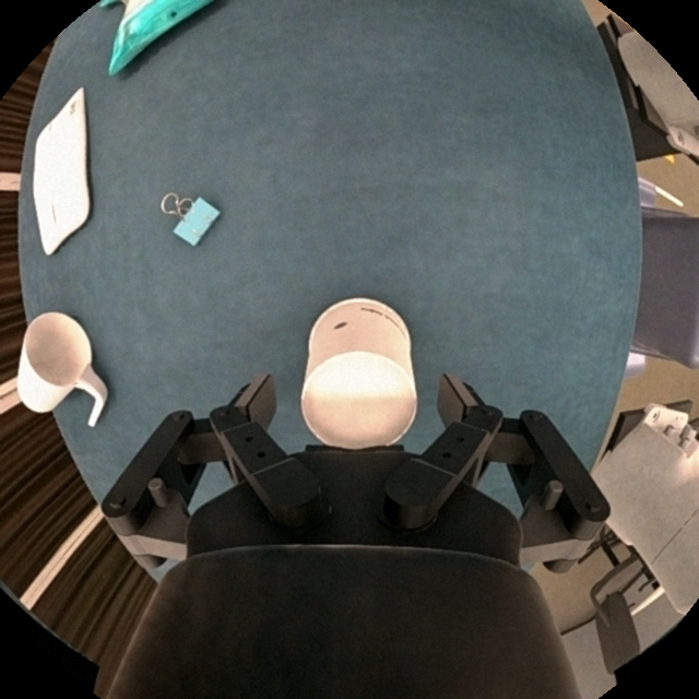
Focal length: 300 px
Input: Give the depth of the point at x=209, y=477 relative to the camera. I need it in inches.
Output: 10.5
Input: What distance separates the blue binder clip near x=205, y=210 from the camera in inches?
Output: 7.0
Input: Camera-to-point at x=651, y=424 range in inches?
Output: 8.6
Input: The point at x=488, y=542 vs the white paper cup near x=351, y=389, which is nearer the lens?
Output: point at x=488, y=542
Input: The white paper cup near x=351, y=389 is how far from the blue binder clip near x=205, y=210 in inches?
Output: 6.4
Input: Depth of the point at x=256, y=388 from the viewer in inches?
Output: 5.1
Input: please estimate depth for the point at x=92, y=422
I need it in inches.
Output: 9.5
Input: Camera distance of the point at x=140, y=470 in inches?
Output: 2.7
